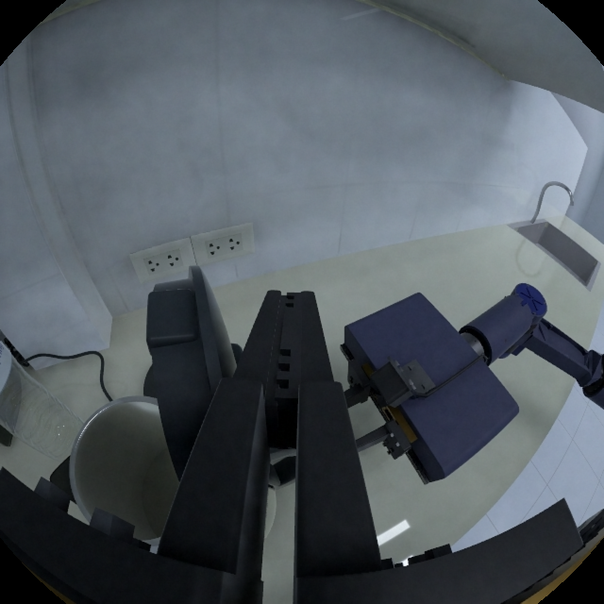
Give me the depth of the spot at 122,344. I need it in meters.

0.410 meters

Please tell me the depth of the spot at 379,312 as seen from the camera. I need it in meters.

0.226 meters

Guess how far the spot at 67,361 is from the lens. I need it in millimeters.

365 millimeters

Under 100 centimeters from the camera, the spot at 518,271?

yes

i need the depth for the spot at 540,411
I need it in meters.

0.315 meters

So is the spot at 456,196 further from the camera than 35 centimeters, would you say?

yes

